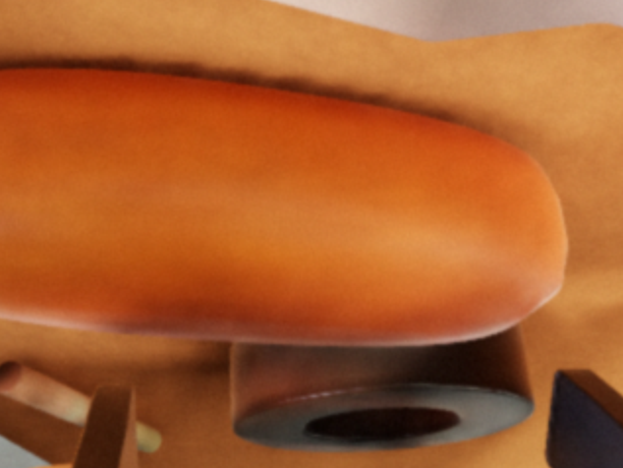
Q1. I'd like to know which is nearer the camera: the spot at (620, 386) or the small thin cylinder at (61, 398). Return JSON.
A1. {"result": "small thin cylinder at (61, 398)"}

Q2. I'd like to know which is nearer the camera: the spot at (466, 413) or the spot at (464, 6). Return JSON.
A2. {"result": "spot at (464, 6)"}

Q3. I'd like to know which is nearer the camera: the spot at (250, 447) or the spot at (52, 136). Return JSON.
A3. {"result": "spot at (52, 136)"}

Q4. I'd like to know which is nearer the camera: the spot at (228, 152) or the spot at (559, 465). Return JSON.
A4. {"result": "spot at (228, 152)"}

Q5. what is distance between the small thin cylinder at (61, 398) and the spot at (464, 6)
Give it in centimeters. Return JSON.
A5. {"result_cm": 15.2}

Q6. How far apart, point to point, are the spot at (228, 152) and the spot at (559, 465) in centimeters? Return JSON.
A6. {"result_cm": 11.2}

